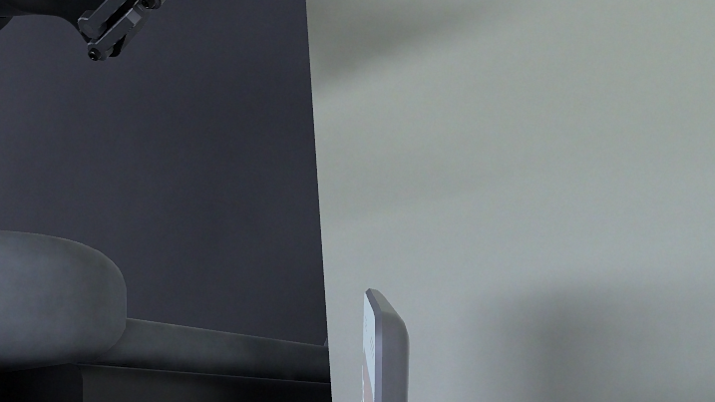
Find the distance between the spot at pixel <318, 355> and the spot at pixel <155, 169>. Measure in metres. Answer in a sentence.
Answer:
The spot at pixel <318, 355> and the spot at pixel <155, 169> are 1.30 m apart.
Figure out whether the spot at pixel <252, 76> or the spot at pixel <11, 355> is nearer the camera. Answer in a sentence.
Answer:
In this photo, of the spot at pixel <11, 355> and the spot at pixel <252, 76>, the one closer to the camera is the spot at pixel <11, 355>.
What is the depth value of the spot at pixel <245, 0> in metres? Answer in a sentence.
Answer:
The spot at pixel <245, 0> appears at a camera distance of 1.75 m.
I want to know how far the spot at pixel <318, 355> is from the camera. Measure in metres. Answer in a sentence.
Answer:
Along the camera's viewing axis, the spot at pixel <318, 355> is 0.61 m out.
What distance is the spot at pixel <155, 169> from the camera at in metres? Answer in a sentence.
Answer:
The camera is separated from the spot at pixel <155, 169> by 1.84 m.
i need the depth for the spot at pixel <220, 297>
Measure in metres. Answer in a sentence.
Answer:
The depth of the spot at pixel <220, 297> is 1.66 m.
what depth is the spot at pixel <132, 239> at
Measure in metres. Answer in a sentence.
Answer:
The estimated depth of the spot at pixel <132, 239> from the camera is 1.85 m.
Please determine how far apart the spot at pixel <11, 355> and the spot at pixel <245, 0> are. Measure in metres. Answer in a sentence.
Answer:
The Euclidean distance from the spot at pixel <11, 355> to the spot at pixel <245, 0> measures 1.42 m.
